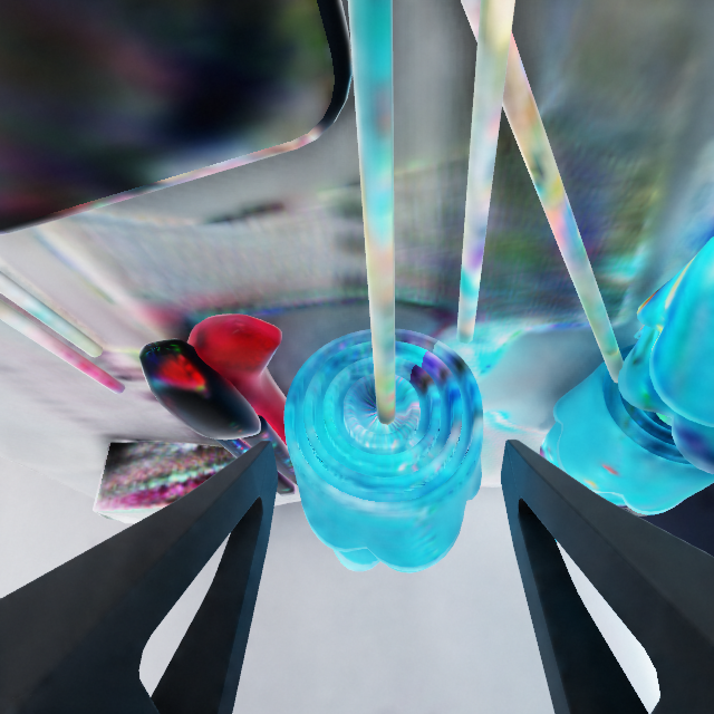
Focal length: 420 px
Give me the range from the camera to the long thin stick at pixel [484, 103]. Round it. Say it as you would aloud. Six centimetres.
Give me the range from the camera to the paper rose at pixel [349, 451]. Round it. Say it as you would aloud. Nine centimetres.
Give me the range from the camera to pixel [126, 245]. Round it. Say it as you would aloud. Nine centimetres.
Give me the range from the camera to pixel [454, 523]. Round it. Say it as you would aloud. Ten centimetres.
